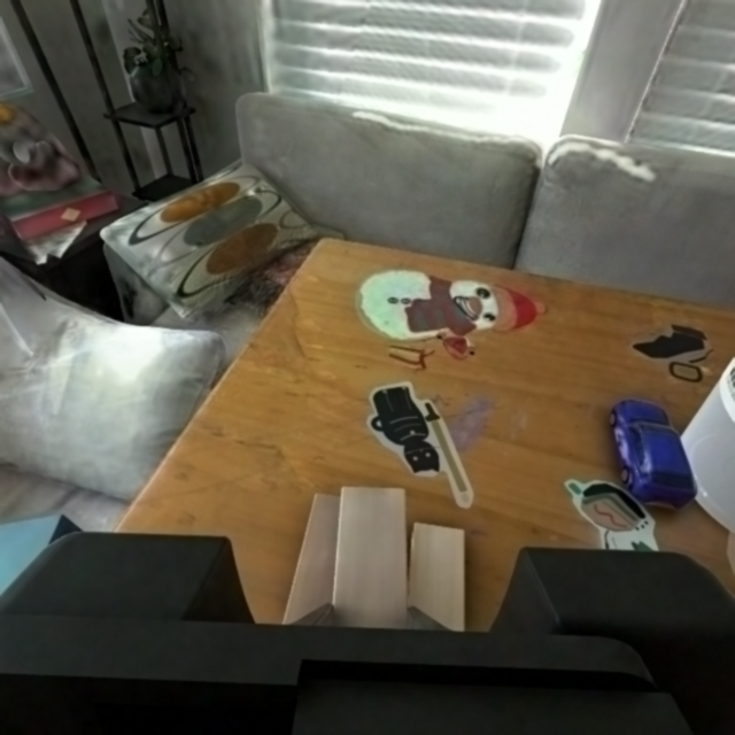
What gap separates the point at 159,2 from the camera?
4.459 ft

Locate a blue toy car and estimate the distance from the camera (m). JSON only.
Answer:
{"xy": [655, 472], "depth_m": 0.240}

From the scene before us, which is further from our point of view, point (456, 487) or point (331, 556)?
point (456, 487)

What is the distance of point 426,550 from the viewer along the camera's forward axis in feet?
0.704

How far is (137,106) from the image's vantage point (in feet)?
5.116

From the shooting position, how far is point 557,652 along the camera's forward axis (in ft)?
0.120

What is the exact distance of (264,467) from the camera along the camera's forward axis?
26.1 centimetres

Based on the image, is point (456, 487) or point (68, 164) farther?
point (68, 164)

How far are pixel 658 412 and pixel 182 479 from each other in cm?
28.5

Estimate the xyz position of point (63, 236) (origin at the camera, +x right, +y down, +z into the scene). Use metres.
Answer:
(-0.794, -0.344, 1.185)

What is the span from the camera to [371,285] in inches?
15.27

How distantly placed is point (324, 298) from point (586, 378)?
0.208m

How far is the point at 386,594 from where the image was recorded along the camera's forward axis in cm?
14.9

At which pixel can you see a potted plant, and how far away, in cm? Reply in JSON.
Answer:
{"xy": [148, 71], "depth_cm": 143.0}

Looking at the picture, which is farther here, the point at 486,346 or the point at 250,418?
the point at 486,346

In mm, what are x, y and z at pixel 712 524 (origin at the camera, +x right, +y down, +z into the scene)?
(185, 84, 244)

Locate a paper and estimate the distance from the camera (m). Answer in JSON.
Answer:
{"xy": [38, 248], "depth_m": 1.140}

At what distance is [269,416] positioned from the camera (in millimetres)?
287

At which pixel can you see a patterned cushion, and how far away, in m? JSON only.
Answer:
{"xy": [225, 248], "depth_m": 1.144}

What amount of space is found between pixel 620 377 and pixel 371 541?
24.4cm

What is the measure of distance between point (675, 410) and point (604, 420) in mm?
52
